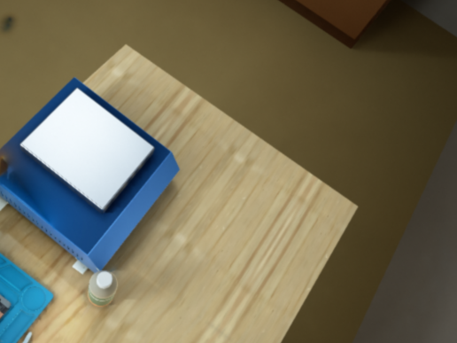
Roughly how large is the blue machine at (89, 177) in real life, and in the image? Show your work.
Physical size ≈ 26.6 cm
Endpoints: (23, 126), (141, 218)
Apparent size = √((141 − 23)² + (218 − 126)²) = 150 px
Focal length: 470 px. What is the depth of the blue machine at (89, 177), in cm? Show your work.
Depth = focal length × physical size / apparent size = 470 × 26.6 / 150 = 83.3 cm
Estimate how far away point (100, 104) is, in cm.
88.2
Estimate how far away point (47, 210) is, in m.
0.787
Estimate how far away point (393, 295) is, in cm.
166.4
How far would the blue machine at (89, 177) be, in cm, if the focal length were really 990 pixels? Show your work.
Depth = focal length × physical size / apparent size = 990 × 26.6 / 150 = 175.6 cm
